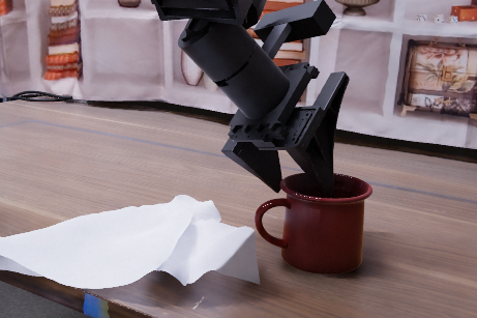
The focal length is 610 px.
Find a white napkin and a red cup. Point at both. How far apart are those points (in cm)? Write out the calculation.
White napkin: pixel (136, 240), depth ~ 58.8 cm
Red cup: pixel (318, 227), depth ~ 58.3 cm
Offset in the image plane ~ 17.6 cm
Depth offset = 58.8 - 58.3 = 0.5 cm
Total distance = sqrt(offset in the image plane**2 + depth offset**2) = sqrt(17.6**2 + 0.5**2) = 17.6 cm
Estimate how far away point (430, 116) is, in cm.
104.2
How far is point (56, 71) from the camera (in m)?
1.462
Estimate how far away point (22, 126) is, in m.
1.181
